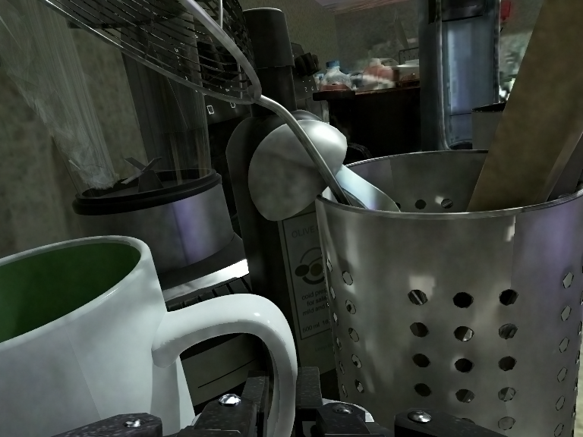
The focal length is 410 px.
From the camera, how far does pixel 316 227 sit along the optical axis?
249mm

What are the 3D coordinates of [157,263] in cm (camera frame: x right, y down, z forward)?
(-10.7, 3.6, 32.3)

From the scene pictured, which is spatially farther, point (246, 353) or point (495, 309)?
point (246, 353)

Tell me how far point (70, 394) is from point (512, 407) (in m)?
0.157

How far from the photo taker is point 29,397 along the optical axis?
100 mm

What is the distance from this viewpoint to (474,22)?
2.384 ft

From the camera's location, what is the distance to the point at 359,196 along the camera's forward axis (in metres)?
0.224

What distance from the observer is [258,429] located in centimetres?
10.0

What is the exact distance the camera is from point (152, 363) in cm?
12.9

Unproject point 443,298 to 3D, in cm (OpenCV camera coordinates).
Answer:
(5.6, 2.9, 14.9)

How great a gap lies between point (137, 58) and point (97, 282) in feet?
0.401

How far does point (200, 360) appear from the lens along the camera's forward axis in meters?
0.291

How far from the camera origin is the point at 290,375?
0.136 meters

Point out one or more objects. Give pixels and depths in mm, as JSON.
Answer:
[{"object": "silver ladle", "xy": [285, 182], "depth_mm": 181}, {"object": "silver round strainer", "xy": [212, 27], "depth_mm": 108}]

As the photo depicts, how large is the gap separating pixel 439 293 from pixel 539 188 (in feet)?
0.161

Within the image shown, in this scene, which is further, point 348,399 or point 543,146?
point 348,399

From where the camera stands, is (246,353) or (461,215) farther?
(246,353)

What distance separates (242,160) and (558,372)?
0.180 m
